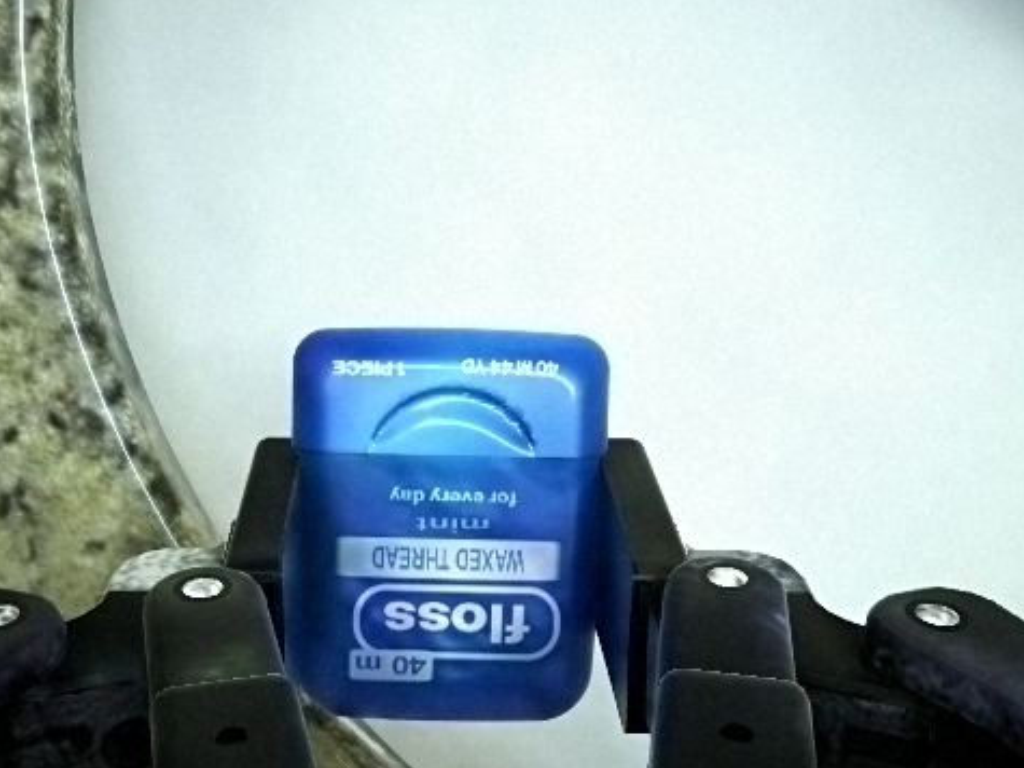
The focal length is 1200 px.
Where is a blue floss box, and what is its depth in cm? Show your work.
Position in the image: (481, 520)
Opposite edges: (440, 720), (452, 328)
Apparent size = √((452 − 440)² + (720 − 328)²) = 392 px
Real size ≈ 5.0 cm
Depth = focal length × real size ÷ apparent size = 1200 × 5.0 ÷ 392 = 15.3 cm
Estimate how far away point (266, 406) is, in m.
0.305
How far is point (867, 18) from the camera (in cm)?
36.9
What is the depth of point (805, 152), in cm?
37.2
